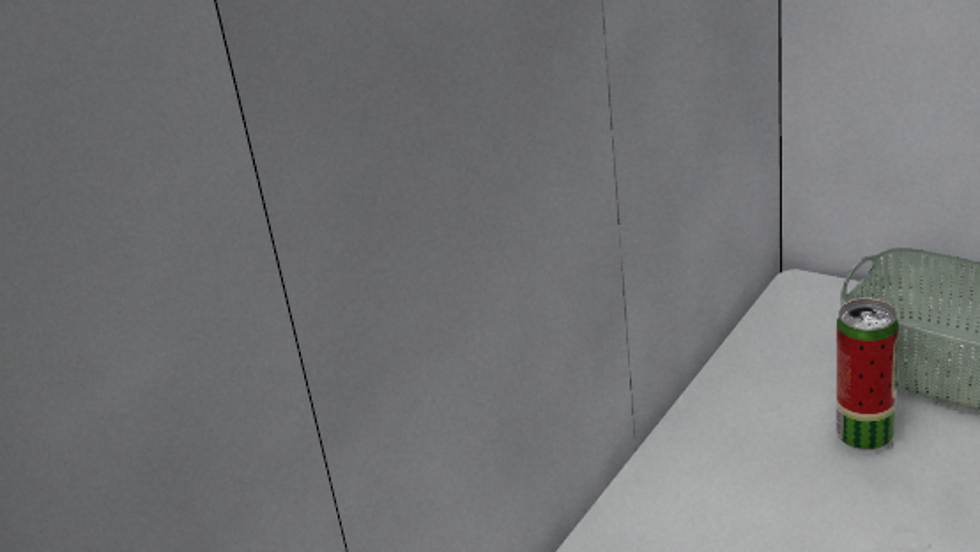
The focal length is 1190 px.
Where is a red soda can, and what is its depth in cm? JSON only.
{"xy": [857, 400], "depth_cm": 114.1}
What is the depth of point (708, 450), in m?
1.199
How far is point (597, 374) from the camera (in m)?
1.107
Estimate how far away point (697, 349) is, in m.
1.311
